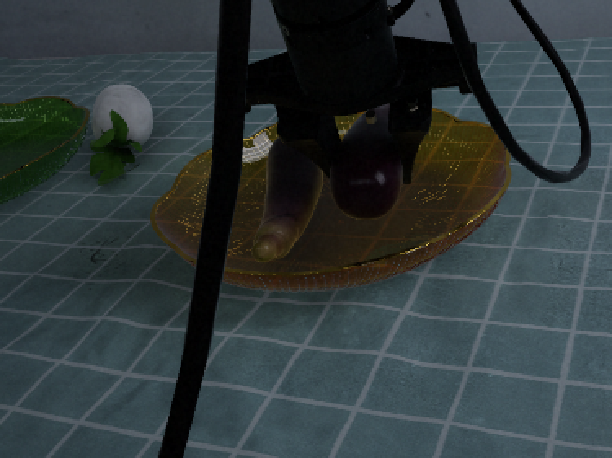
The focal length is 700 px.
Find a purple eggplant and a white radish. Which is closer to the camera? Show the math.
Purple eggplant: pixel (283, 207), depth ≈ 45.9 cm
White radish: pixel (126, 134), depth ≈ 63.3 cm
Compare the depths: 45.9 < 63.3
Answer: purple eggplant
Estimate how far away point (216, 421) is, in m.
0.353
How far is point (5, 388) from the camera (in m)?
0.400
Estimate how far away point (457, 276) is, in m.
0.429
